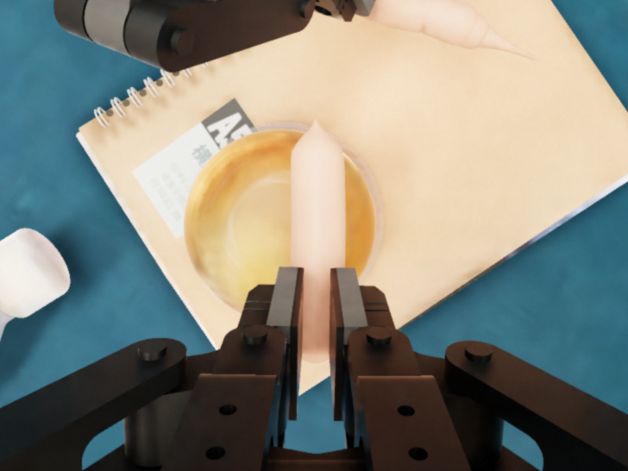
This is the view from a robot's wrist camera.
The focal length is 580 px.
Weighing the point at x=350, y=459 against the clear plastic bottle at x=3, y=270 for camera distance, the nearer is the point at x=350, y=459.
The camera is separated from the point at x=105, y=81 by 26 cm.
Ranking the point at x=296, y=388 and the point at x=79, y=180 by depth, the farther comes out as the point at x=79, y=180.
The actual distance between the point at x=79, y=180 and the clear plastic bottle at x=3, y=270 is close to 6 cm.
